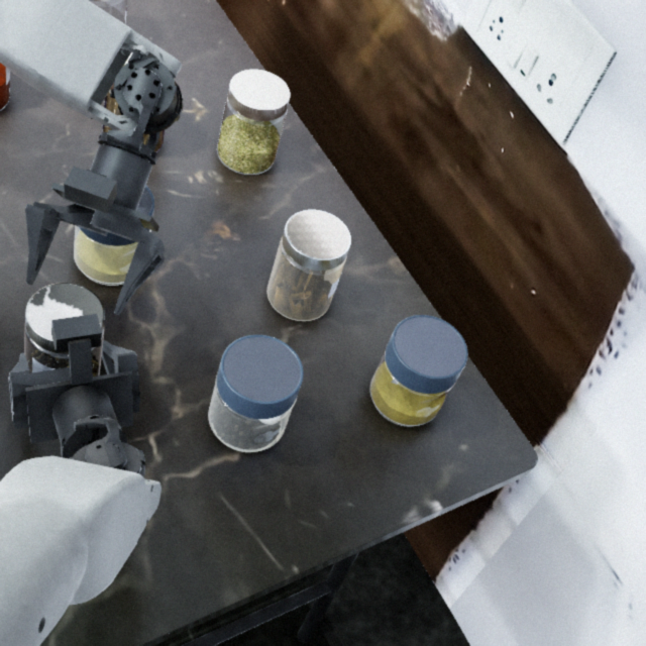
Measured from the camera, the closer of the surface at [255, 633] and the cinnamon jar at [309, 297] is the cinnamon jar at [309, 297].
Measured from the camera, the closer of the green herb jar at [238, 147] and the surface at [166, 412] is the surface at [166, 412].
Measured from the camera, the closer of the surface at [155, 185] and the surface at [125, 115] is the surface at [125, 115].
